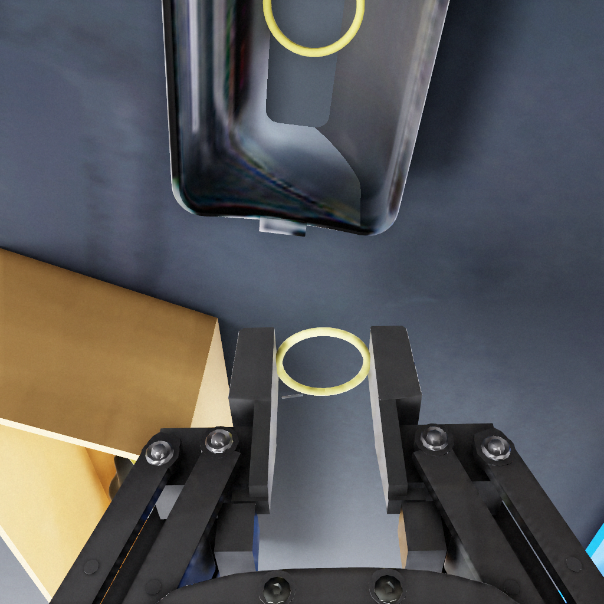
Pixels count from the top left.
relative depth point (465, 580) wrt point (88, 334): -8.4 centimetres.
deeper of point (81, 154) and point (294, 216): Point (81, 154).
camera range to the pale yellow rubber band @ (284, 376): 13.6 centimetres.
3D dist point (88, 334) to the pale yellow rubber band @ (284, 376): 6.4 centimetres.
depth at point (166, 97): 14.5 centimetres.
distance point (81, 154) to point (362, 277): 8.0 centimetres.
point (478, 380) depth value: 20.3 centimetres.
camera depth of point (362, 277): 17.8 centimetres.
